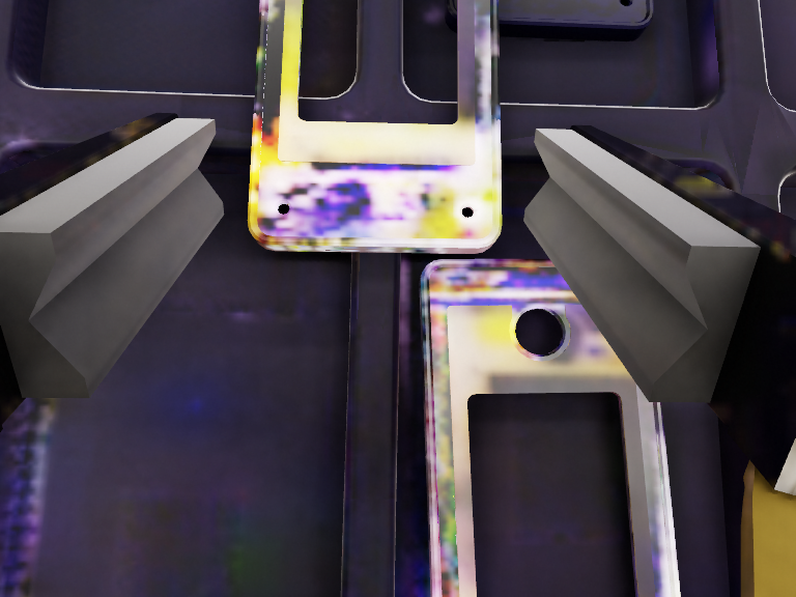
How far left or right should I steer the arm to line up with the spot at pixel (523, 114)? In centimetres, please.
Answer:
3.4 cm right, more or less.
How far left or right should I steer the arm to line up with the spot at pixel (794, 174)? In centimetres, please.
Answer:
10.0 cm right, more or less.
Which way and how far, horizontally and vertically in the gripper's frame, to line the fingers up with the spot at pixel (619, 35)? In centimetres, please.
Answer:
It's 6.3 cm right and 2.5 cm up in the gripper's frame.
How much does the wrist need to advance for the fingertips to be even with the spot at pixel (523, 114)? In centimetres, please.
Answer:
0.8 cm.
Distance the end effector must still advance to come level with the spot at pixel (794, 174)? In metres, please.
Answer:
Approx. 0.005 m.
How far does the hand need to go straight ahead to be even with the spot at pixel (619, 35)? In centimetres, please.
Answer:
3.2 cm along the approach axis.
